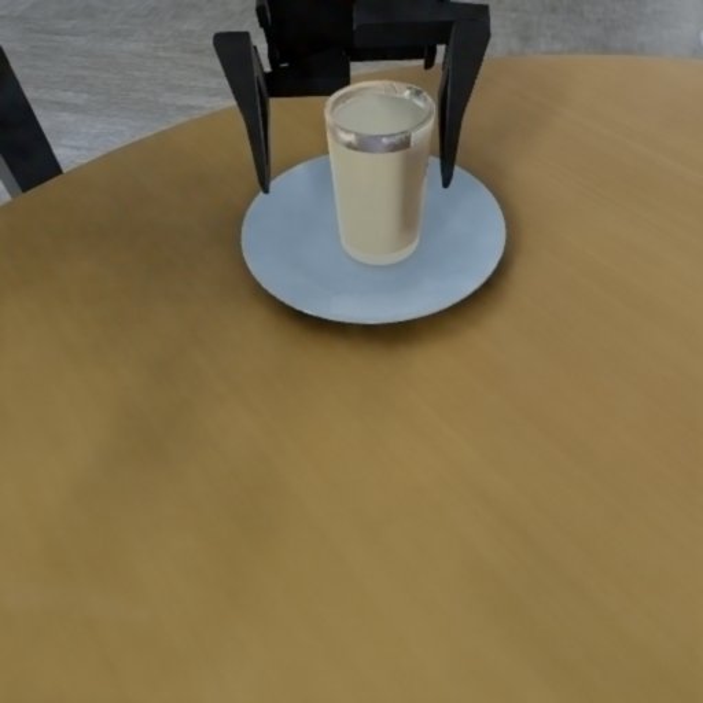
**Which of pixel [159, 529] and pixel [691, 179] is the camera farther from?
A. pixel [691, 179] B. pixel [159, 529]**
A

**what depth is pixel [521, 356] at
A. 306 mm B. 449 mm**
A

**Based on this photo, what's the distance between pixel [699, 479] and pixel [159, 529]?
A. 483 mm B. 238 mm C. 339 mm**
B

